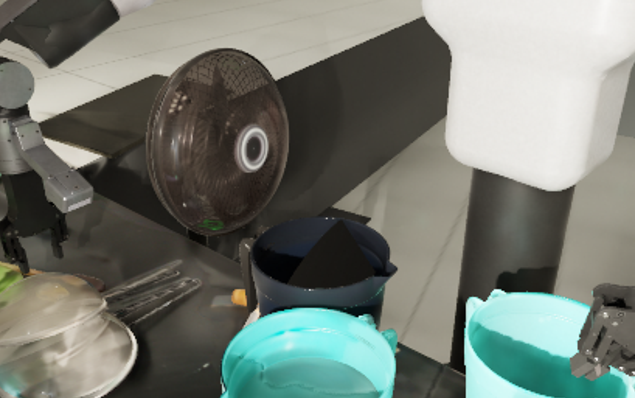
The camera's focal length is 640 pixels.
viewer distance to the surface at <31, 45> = 31.3 inches
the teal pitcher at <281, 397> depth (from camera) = 23.8 inches
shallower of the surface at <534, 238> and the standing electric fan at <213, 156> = the surface at <534, 238>
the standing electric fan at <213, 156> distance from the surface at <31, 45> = 13.2 inches
